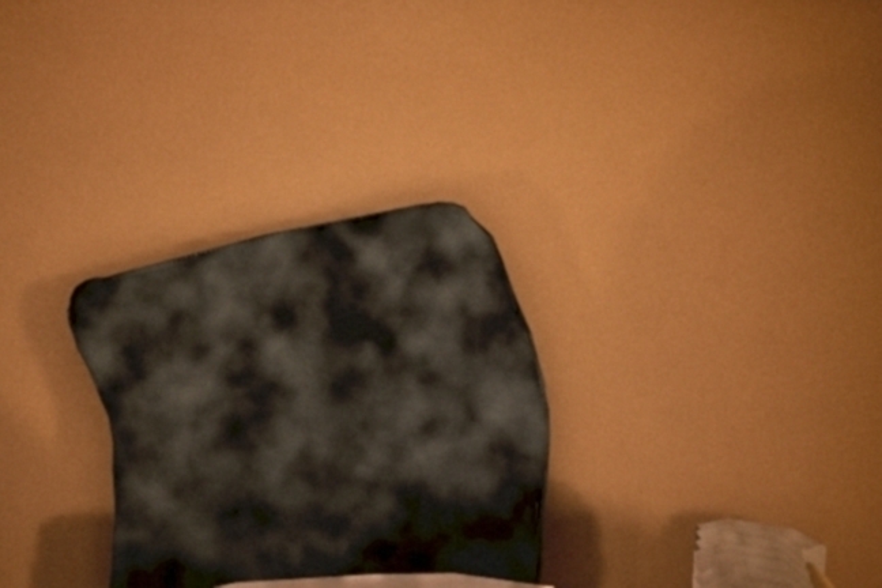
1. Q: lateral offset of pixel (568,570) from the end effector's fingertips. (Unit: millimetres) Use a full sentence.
With respect to the gripper tips, the lateral displacement of pixel (568,570) is 39 mm right.
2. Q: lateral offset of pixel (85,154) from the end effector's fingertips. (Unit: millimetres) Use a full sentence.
With respect to the gripper tips, the lateral displacement of pixel (85,154) is 49 mm left.
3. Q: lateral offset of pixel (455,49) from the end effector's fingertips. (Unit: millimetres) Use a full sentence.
With respect to the gripper tips, the lateral displacement of pixel (455,49) is 20 mm right.
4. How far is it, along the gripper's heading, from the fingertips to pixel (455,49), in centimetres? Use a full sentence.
Moving straight along its axis, the tool tip reaches the level of pixel (455,49) after 5.0 cm.
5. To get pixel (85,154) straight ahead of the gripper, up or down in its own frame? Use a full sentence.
In the gripper's own frame, the vertical direction toward pixel (85,154) is up.
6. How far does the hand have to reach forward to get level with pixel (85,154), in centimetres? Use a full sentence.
Counting only the direction the gripper points, pixel (85,154) is ahead of the jaw tips by 5.1 cm.
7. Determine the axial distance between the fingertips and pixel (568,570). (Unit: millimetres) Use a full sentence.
The along-axis distance from the fingertips to pixel (568,570) works out to 24 mm.
